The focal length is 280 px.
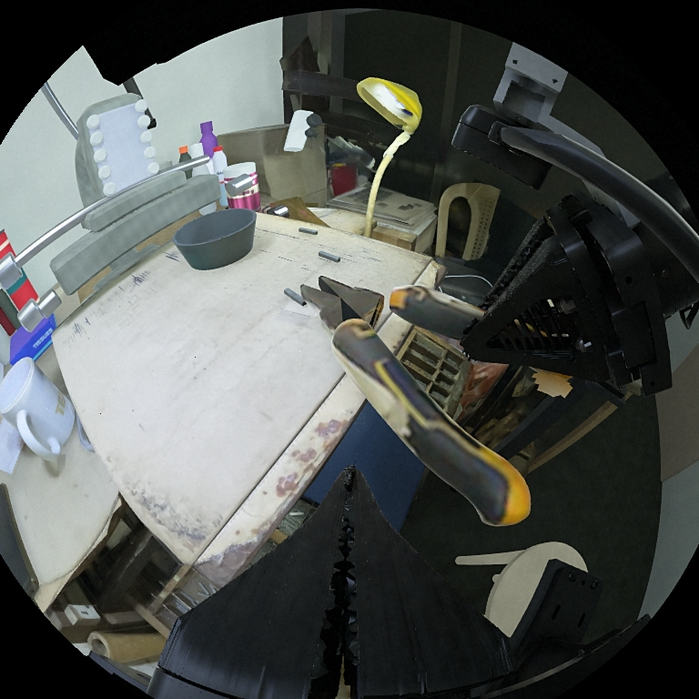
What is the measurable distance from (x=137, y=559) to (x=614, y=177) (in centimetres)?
47.7

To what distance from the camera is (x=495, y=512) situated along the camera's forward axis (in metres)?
0.074

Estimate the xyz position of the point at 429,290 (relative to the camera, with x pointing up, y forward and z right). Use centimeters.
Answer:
(3.3, 15.0, 4.5)

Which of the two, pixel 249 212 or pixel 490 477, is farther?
pixel 249 212

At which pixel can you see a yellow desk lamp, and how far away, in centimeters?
[400,102], 26.8 centimeters

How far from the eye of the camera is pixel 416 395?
10.3 centimetres

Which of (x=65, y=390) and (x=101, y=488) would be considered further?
(x=65, y=390)

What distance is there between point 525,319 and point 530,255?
3.8 cm

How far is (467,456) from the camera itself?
8.6cm

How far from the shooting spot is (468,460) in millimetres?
85

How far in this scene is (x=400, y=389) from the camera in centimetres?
10.6

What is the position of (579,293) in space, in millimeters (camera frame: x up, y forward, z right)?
(20, 76, 84)

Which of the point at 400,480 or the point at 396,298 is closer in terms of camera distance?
the point at 396,298

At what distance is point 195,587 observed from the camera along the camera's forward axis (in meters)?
0.279

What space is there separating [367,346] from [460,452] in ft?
0.194

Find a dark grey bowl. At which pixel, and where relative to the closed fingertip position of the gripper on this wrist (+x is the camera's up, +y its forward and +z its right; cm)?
(221,248), offset (13.8, 13.1, -11.6)

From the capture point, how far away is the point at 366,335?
4.94 inches

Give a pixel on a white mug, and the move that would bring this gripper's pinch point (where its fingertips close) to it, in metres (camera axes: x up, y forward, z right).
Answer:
[53, 420], offset (-0.035, 0.091, -0.343)

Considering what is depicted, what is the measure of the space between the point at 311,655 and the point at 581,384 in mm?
557

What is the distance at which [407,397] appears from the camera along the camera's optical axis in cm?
10.4
